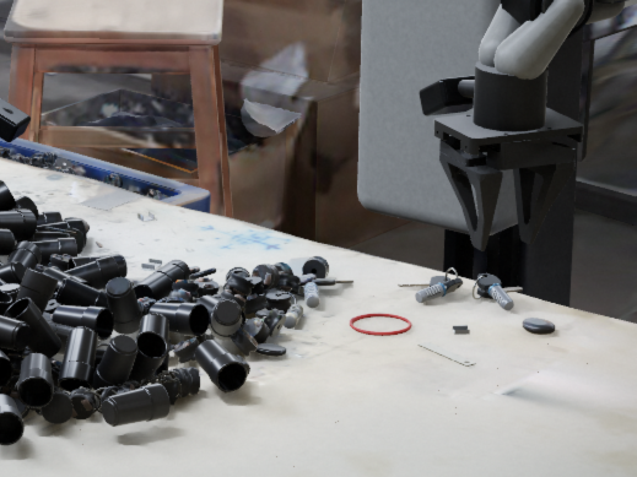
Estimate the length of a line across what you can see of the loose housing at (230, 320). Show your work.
True size ~ 2.6 cm
Opposite edges: (209, 320), (243, 320)
Size in pixels = 243 - 209 = 34 px
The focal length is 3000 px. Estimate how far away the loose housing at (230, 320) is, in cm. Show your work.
Depth = focal length * true size / size in pixels = 3000 * 2.6 / 34 = 229.4 cm
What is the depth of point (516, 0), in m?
2.312
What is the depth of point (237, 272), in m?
2.416
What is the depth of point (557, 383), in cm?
223.5
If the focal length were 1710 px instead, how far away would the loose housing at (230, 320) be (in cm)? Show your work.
Depth = focal length * true size / size in pixels = 1710 * 2.6 / 34 = 130.8 cm
